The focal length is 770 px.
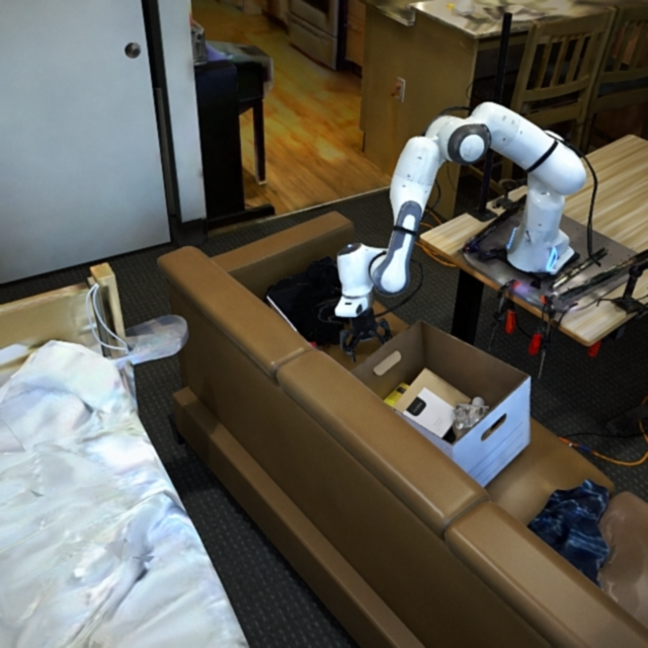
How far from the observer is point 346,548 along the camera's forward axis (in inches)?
80.70

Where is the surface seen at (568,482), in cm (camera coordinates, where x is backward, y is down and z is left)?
(-213.5, 44.1, -68.0)

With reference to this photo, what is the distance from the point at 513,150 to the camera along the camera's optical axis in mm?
2064

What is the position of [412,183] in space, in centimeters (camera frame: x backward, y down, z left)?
(-201.5, -36.8, -23.3)

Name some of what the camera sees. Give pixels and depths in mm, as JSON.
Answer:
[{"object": "bar chair", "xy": [534, 89], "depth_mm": 3490}]

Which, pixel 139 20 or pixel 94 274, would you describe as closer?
pixel 94 274

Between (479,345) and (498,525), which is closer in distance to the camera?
(498,525)

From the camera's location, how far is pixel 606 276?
7.558 ft

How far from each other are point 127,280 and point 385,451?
2243 millimetres

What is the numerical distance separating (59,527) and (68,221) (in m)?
2.10

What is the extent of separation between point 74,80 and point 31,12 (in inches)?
11.86

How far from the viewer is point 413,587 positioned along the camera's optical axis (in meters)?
1.82

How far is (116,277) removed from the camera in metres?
3.60

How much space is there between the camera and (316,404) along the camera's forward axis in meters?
1.78

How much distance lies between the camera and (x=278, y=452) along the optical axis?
217.2cm

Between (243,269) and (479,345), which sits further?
(479,345)

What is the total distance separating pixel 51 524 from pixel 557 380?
6.910 feet

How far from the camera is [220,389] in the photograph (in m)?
2.35
